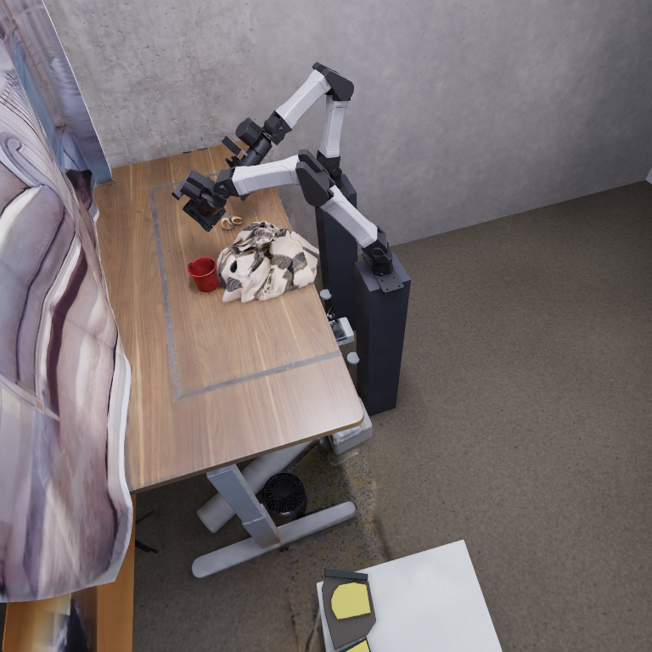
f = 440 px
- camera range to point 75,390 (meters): 1.0
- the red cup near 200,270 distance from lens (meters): 1.4
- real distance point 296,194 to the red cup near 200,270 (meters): 1.0
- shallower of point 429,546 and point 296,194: point 429,546
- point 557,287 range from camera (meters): 2.5
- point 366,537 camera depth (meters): 1.7
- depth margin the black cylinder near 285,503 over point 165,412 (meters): 0.6
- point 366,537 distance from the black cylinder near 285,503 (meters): 0.3
